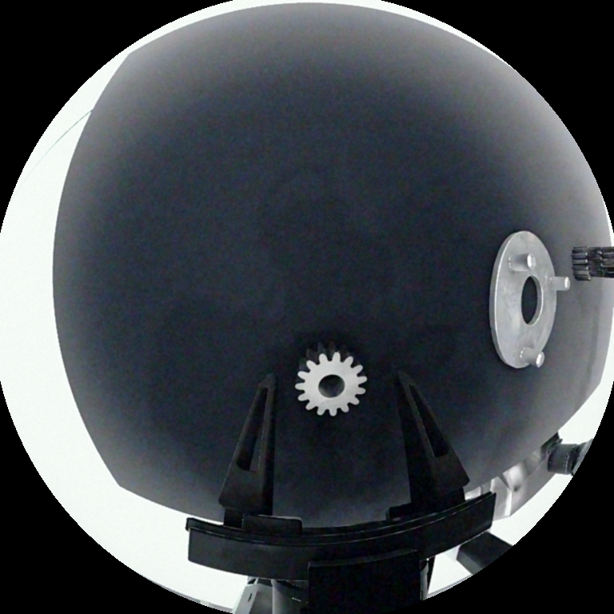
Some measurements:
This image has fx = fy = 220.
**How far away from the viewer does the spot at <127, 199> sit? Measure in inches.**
5.1 inches.

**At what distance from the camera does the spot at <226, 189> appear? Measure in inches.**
5.2 inches.

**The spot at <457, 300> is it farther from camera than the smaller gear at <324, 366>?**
Yes.

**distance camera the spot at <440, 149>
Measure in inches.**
5.0 inches.

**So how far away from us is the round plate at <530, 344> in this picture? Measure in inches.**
5.3 inches.

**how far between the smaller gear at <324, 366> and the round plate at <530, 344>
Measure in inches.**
8.7 inches.

